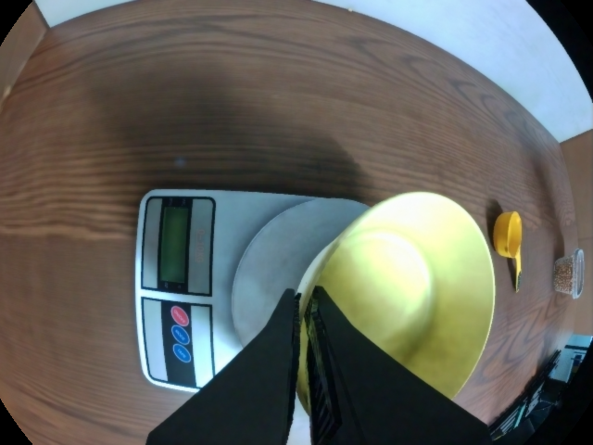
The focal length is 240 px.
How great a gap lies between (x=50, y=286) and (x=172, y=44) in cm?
27.9

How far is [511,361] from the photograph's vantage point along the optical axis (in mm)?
253

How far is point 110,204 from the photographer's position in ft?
0.51

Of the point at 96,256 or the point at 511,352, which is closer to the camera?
the point at 96,256

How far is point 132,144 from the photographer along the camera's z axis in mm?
167

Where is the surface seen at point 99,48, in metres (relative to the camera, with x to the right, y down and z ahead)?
(-0.244, -0.215, 0.164)

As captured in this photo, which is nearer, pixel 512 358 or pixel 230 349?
pixel 230 349

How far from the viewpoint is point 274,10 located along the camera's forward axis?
0.743 feet

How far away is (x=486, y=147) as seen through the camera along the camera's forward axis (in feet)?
0.94

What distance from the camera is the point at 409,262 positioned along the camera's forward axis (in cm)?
13.4

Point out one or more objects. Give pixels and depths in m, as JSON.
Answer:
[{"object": "yellow scoop", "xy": [507, 247], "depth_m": 0.224}]

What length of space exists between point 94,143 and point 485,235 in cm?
46.8

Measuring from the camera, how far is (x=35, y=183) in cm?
13.3

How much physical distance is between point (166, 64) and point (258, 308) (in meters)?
0.25

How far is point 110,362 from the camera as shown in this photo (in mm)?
135

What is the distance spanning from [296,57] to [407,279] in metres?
0.24

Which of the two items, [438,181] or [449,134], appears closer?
[438,181]

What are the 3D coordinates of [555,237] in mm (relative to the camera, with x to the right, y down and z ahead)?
(681, 40, 355)
